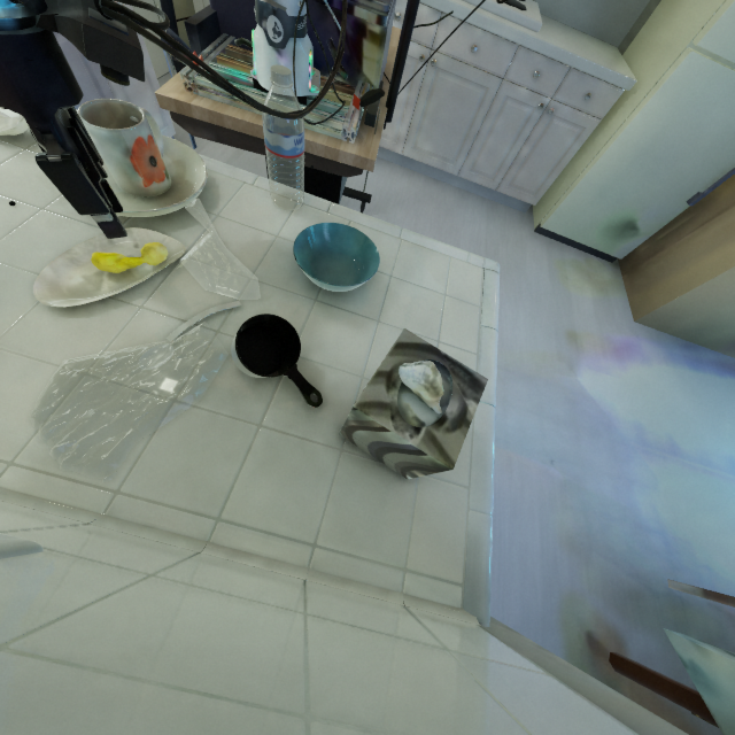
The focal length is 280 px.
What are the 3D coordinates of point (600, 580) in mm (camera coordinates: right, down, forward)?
(1044, 956, 1246)

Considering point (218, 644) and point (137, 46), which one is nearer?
point (218, 644)

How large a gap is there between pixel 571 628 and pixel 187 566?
1619 mm

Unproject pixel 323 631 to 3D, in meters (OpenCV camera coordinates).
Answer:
(-0.029, 0.174, 0.183)

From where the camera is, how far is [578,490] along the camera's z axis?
4.638ft

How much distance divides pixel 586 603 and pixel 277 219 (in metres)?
1.833

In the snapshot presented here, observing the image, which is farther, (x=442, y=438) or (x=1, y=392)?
(x=1, y=392)

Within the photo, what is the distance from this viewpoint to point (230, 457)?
34.0cm

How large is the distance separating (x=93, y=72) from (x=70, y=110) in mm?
1718

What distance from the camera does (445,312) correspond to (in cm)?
51.6

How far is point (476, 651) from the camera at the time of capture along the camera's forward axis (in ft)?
0.735

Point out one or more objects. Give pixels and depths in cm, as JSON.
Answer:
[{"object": "white mug", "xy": [136, 173], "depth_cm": 44.6}, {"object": "tissue box", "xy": [394, 435], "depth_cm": 26.9}, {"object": "clear plastic bag", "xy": [82, 414], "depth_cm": 32.2}, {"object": "clear plastic wrap", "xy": [217, 276], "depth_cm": 44.2}, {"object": "black pot", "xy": [260, 335], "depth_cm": 38.8}, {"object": "blue bowl", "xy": [337, 246], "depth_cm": 51.5}]

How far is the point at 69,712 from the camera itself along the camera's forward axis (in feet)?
0.266

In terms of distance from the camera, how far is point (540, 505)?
1339mm

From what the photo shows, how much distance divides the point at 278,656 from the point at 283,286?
0.442 metres

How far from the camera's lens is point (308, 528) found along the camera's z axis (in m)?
0.324

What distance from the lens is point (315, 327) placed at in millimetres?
444

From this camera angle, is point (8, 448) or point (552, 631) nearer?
point (8, 448)
